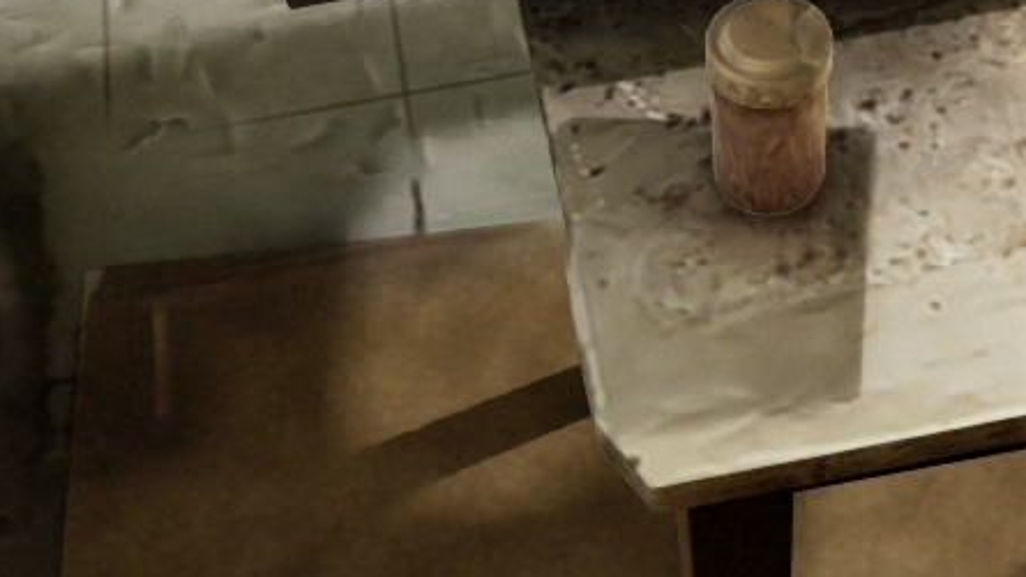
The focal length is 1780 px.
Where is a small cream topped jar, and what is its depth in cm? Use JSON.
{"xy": [782, 155], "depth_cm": 68.9}
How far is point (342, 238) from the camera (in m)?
1.668
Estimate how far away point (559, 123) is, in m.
0.756
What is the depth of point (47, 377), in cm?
160.8
